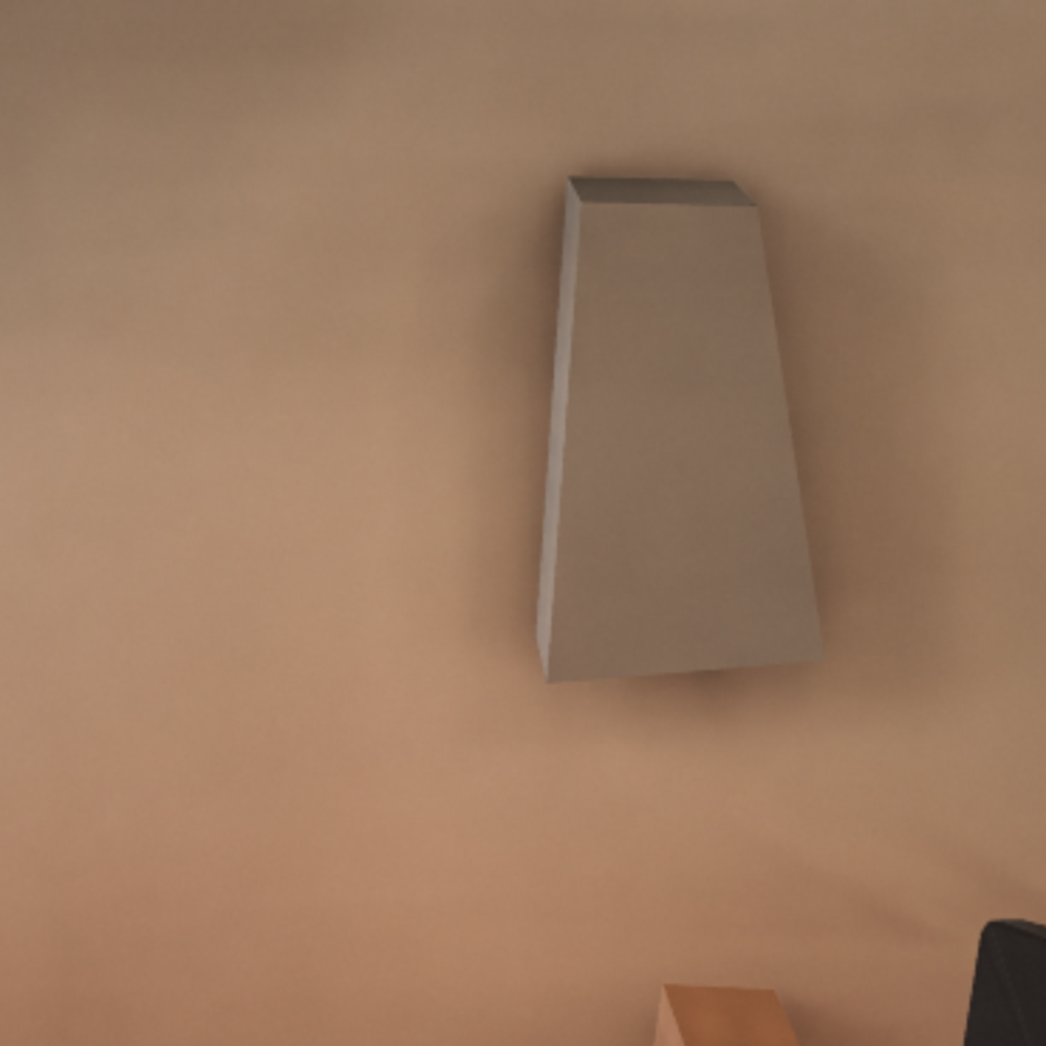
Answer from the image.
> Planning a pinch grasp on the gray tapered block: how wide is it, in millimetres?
70 mm
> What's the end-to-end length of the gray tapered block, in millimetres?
152 mm
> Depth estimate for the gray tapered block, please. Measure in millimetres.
546 mm
